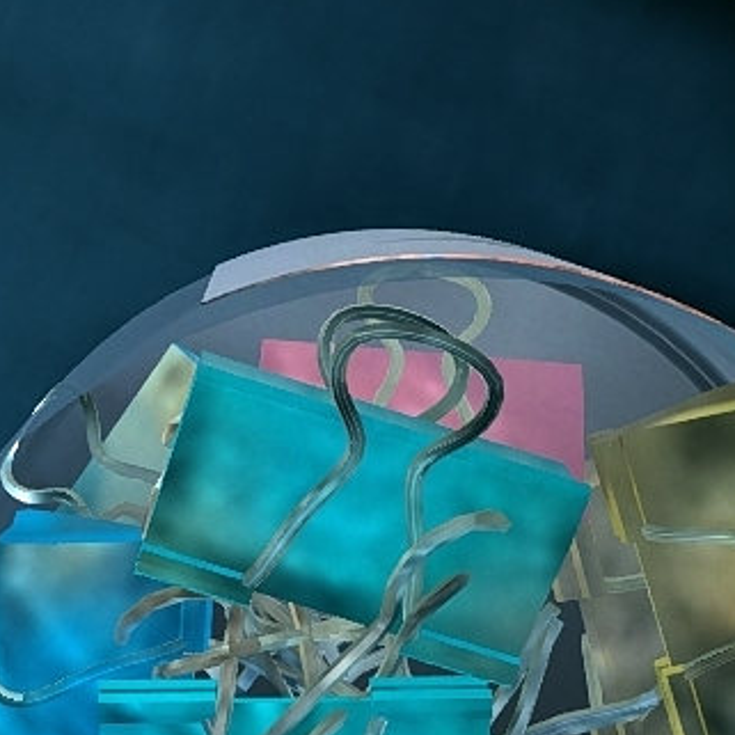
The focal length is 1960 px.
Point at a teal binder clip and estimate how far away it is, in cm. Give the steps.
Location: (337, 520)
Edges: (182, 414), (574, 535)
Span in the image = √((574 − 182)² + (535 − 414)²) = 410 px
Real span ≈ 3.2 cm
Distance from the camera = focal length × real span ÷ span in the image = 1960 × 3.2 ÷ 410 = 15.3 cm
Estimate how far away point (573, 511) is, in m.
0.153
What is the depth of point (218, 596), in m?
0.158
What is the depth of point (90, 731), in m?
0.168
